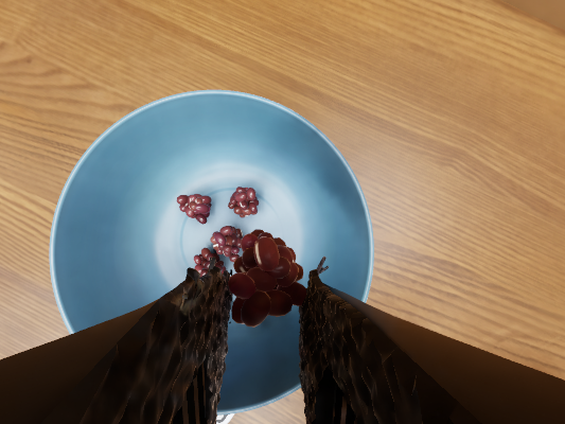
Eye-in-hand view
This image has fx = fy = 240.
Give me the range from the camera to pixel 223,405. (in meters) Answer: ~0.124m
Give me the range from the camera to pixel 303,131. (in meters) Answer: ~0.137m
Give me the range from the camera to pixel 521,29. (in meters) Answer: ~0.253m
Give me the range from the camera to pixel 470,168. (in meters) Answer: ~0.243m
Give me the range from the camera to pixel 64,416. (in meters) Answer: ~0.013m
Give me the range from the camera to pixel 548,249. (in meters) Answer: ~0.242m
